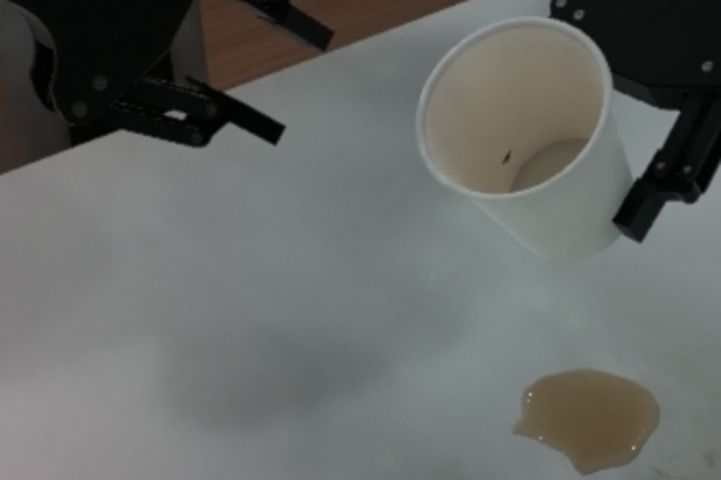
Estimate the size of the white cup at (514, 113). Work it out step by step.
Physical size ≈ 9.5 cm
Endpoints: (495, 22), (546, 259)
Apparent size = √((546 - 495)² + (259 - 22)²) = 242 px
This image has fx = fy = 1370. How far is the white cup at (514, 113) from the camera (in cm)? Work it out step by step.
Depth = focal length × physical size / apparent size = 1370 × 9.5 / 242 = 53.8 cm
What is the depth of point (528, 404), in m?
0.698
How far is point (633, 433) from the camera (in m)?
0.683
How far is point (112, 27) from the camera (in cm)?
41.4
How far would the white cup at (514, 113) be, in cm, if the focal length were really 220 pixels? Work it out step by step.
Depth = focal length × physical size / apparent size = 220 × 9.5 / 242 = 8.6 cm
